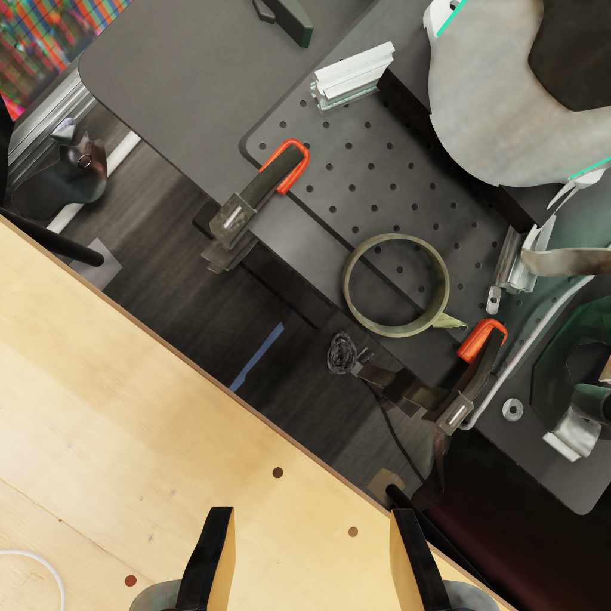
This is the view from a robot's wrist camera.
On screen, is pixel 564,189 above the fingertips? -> Yes.
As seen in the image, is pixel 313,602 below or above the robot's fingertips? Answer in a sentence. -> Pixel 313,602 appears below the robot's fingertips in the image.
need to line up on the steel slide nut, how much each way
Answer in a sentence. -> Adjust 6.4 inches right and 1.1 inches up.
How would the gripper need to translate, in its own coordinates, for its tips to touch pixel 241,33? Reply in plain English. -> 2.2 inches left, 10.3 inches up and 10.5 inches forward, relative to the hand.
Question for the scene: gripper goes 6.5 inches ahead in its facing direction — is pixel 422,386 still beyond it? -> yes
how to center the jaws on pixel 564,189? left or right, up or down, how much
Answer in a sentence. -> Move the gripper 7.8 inches right and 5.0 inches up.
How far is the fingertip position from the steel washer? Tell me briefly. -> 12.0 inches, roughly.
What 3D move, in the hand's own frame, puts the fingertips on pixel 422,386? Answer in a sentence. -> Using the gripper's own axes, the move from the fingertips to pixel 422,386 is 4.3 inches right, 1.9 inches down and 9.8 inches forward.
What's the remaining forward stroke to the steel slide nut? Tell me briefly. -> Estimated 9.3 inches.
